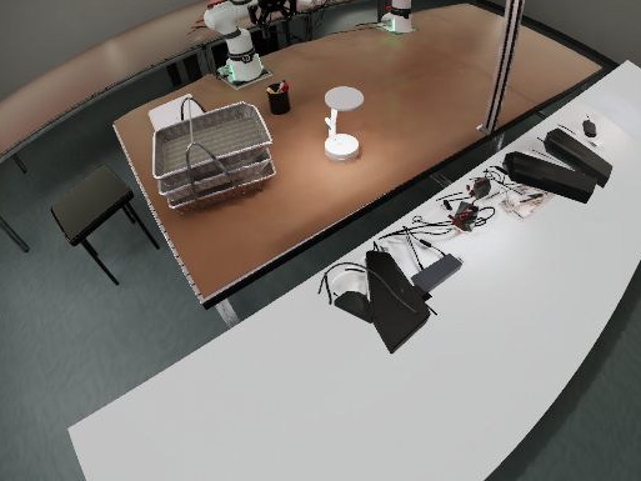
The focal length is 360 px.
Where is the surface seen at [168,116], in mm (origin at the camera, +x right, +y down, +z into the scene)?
(-666, -550, 1437)

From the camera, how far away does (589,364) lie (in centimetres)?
138.2

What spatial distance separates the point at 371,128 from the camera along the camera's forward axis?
128.3 centimetres

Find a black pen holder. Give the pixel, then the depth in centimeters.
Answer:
(279, 100), 131.7 centimeters

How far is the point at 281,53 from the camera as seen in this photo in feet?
5.745

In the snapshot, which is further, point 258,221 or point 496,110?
point 496,110

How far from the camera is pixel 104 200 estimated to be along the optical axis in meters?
1.564

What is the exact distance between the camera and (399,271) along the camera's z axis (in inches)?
41.86

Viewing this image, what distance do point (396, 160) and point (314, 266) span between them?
0.819 m

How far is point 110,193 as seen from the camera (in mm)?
1592

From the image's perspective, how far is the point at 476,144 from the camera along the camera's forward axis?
1225 mm

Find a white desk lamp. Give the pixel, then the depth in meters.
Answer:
(352, 99), 1.003 meters

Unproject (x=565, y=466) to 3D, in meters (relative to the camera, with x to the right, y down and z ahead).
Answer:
(1.090, 0.973, 1.116)

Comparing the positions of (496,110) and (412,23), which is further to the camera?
(412,23)

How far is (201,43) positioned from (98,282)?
160.9 cm

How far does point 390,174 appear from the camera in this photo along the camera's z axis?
3.704 ft

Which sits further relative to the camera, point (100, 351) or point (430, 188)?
point (430, 188)

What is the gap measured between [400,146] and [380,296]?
53.3 centimetres

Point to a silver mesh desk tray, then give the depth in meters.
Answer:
(233, 160), 0.991 meters

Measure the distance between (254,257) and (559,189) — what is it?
123.7 centimetres
